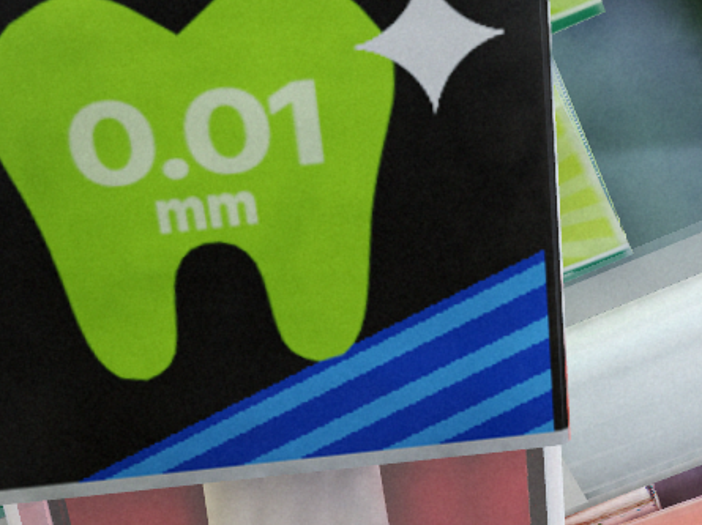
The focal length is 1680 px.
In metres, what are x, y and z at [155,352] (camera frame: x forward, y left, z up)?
(0.107, 0.012, -0.006)

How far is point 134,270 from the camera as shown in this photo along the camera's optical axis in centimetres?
10.4

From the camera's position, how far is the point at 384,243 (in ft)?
0.340

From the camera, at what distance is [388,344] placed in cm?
10.7

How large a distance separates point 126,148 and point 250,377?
0.057ft

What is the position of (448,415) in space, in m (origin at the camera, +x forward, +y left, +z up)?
(0.110, -0.006, -0.010)

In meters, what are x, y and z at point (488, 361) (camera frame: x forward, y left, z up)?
(0.108, -0.009, -0.006)

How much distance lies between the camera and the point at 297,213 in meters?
0.103

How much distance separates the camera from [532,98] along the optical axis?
0.327 feet

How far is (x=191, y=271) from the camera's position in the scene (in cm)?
10.4

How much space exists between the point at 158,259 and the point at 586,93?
0.425 ft

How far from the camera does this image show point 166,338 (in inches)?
4.18

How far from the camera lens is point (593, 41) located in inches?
8.91

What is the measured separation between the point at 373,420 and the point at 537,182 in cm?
2.0

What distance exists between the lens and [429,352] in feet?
0.352
